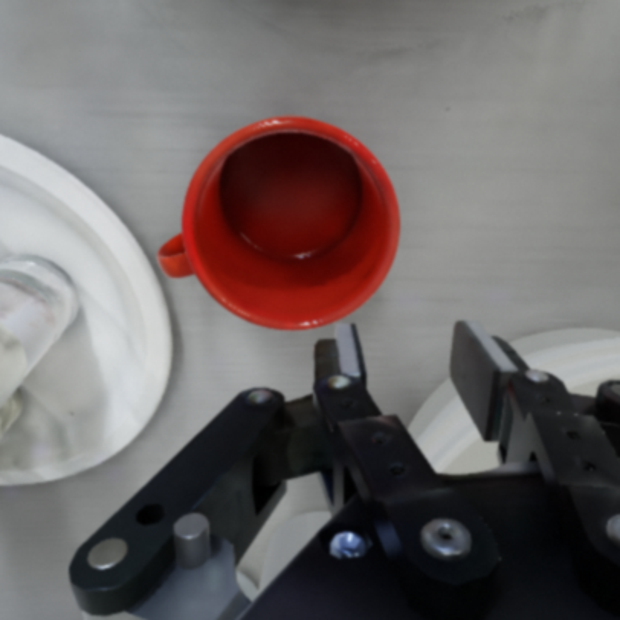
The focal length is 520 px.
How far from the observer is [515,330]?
1.100 ft

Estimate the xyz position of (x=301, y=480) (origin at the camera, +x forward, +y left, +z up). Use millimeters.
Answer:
(381, 6, -125)

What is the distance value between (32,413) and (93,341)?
0.233 ft

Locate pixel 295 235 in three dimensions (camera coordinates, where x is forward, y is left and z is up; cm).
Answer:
(30.2, 0.8, 4.2)

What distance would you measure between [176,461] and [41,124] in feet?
0.796

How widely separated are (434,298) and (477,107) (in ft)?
0.361

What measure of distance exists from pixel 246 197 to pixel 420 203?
9.8 centimetres

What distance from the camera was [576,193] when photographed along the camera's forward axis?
29.9cm

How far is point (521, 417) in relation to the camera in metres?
0.110

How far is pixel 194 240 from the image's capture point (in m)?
0.221

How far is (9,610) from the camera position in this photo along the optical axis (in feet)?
1.399

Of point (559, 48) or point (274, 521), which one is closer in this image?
point (559, 48)

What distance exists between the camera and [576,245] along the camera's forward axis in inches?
12.30

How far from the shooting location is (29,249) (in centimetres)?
29.9

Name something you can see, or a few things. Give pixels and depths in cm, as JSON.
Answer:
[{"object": "red cup", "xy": [281, 203], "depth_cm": 29.4}, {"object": "grinder", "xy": [17, 289], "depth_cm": 26.4}]

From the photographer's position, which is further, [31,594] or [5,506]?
[31,594]

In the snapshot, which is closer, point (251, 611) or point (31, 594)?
point (251, 611)

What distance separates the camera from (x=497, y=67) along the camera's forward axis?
0.888ft
